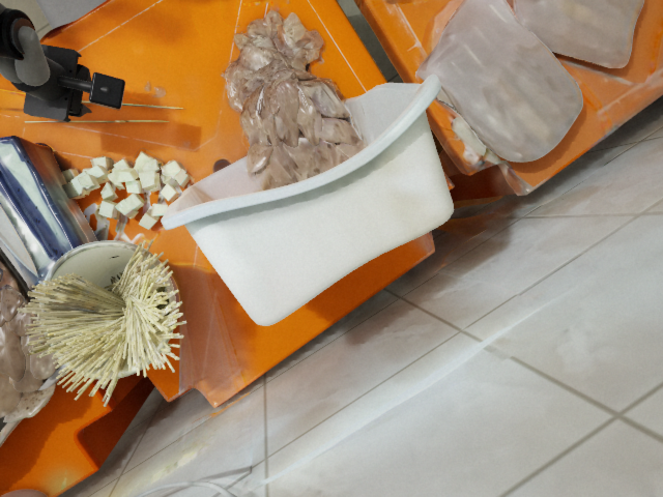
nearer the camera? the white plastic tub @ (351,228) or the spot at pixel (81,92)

the white plastic tub @ (351,228)

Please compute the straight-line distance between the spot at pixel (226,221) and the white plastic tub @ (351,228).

14.3 centimetres

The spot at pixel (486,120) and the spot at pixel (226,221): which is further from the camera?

the spot at pixel (486,120)

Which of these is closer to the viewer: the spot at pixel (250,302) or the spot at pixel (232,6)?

the spot at pixel (250,302)

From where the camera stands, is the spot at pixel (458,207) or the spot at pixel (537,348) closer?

the spot at pixel (537,348)

